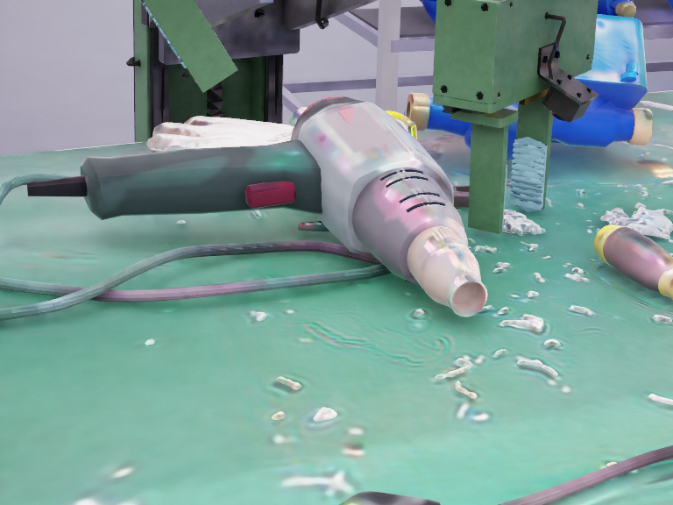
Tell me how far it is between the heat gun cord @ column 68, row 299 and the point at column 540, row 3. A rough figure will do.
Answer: approx 36 cm
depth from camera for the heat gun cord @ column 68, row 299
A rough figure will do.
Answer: 101 cm.
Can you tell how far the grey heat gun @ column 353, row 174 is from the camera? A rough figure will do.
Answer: The camera is 109 cm from the grey heat gun @ column 353, row 174.
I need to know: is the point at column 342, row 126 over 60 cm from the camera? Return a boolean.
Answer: true
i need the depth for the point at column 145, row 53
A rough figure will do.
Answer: 164 cm from the camera.
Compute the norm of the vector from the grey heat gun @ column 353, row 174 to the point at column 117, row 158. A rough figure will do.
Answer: Estimated: 16 cm.
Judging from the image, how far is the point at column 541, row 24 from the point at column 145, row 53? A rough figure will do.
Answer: Somewhere around 60 cm.
